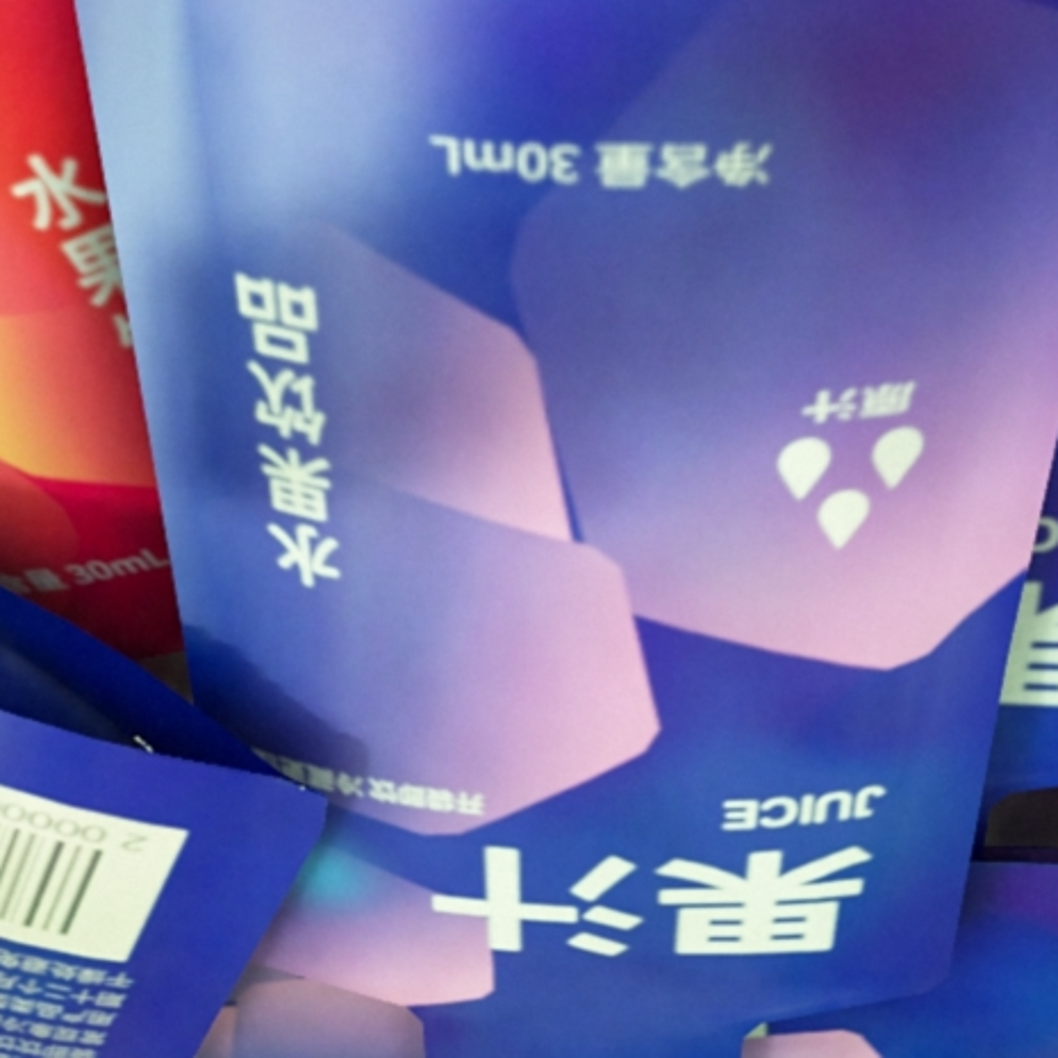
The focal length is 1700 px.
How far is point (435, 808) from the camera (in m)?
0.139
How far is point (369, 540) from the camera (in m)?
0.122
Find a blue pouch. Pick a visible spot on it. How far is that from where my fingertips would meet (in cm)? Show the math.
Where the fingertips would meet: at (608, 737), depth ≈ 10.7 cm
Blue pouch: at (481, 494), depth ≈ 11.7 cm
Ahead = object depth - fingertip depth = 11.7 - 10.7 = 1.0 cm
Right of the fingertips ≈ -0.8 cm
Down from the fingertips ≈ -1.4 cm
Distance = √(ahead² + right² + down²) = √(1.0² + (-0.8)² + (-1.4)²) = 1.9 cm
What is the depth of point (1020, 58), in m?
0.101
